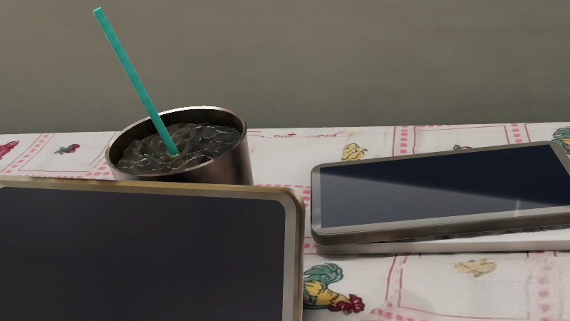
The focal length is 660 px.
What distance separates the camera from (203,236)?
31.1 cm

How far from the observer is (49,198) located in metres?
0.339

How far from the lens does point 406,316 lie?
0.323 metres

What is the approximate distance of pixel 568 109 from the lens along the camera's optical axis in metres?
0.470

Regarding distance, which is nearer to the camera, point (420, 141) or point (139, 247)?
point (139, 247)

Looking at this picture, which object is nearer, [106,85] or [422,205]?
[422,205]

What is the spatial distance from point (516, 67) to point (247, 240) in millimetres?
261

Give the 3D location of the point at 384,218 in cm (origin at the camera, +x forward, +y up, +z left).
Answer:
(36.8, -3.3, -5.6)

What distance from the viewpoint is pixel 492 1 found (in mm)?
443

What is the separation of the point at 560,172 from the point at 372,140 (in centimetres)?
13.3

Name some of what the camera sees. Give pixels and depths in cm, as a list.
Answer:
- leaning phone (120, 236): 32.6 cm
- copper-brown cup (202, 145): 37.2 cm

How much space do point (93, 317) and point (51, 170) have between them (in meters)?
0.196

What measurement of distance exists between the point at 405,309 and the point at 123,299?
140mm

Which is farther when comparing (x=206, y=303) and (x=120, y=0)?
(x=120, y=0)

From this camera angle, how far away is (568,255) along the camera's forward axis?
0.348 meters

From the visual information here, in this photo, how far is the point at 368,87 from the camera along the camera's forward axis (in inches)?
19.50

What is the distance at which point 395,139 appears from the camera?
1.539 ft

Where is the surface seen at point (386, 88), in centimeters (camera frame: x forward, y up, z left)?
(49.3, 5.4, -7.6)
